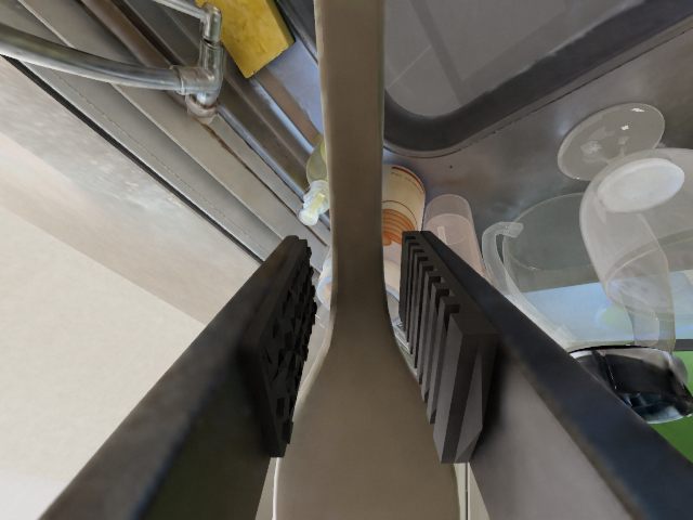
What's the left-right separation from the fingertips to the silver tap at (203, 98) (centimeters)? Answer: left by 16.2
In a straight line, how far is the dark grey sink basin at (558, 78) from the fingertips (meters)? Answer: 0.335
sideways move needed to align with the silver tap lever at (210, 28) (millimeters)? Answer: left by 127
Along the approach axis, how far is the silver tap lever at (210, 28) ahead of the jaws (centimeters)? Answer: 23.0
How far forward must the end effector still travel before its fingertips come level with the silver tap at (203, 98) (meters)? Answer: 0.263
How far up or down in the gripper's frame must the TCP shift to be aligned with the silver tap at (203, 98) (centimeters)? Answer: up by 7.7
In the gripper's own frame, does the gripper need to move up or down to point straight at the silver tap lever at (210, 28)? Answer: up
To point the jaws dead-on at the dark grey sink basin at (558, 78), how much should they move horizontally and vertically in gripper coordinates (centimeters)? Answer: right by 20.2 / up by 9.1
